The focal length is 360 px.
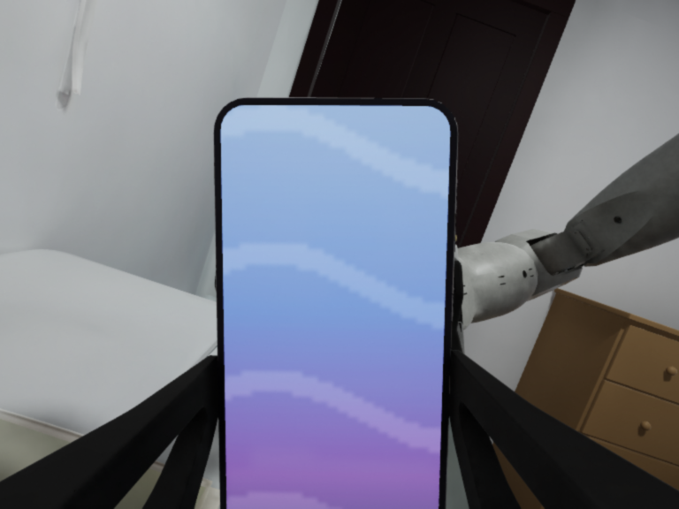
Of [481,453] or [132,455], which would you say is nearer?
[132,455]

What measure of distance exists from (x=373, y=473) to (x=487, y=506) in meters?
0.034

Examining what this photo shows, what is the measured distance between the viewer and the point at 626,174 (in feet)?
1.616

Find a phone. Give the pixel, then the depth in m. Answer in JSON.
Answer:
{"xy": [341, 197], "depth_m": 0.103}

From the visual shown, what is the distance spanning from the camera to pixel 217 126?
0.103m

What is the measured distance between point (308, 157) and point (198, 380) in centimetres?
6.7

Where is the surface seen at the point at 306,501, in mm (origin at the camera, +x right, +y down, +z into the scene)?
(-10, 74, 110)

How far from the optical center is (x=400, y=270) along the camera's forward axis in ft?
0.341

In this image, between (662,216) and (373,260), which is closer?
(373,260)

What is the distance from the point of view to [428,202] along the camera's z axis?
0.335 feet

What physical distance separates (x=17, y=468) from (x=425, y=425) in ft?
0.954

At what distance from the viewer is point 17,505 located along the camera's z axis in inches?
2.08

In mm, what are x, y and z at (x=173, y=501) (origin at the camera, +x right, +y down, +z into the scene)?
(-40, 60, 89)

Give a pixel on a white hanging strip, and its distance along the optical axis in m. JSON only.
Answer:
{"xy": [82, 43], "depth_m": 0.628}

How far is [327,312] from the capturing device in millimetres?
105

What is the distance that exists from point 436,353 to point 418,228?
0.037 metres

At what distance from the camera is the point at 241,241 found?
0.343 feet

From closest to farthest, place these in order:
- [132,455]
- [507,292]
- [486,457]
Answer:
[132,455]
[486,457]
[507,292]

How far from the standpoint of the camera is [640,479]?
0.177 feet
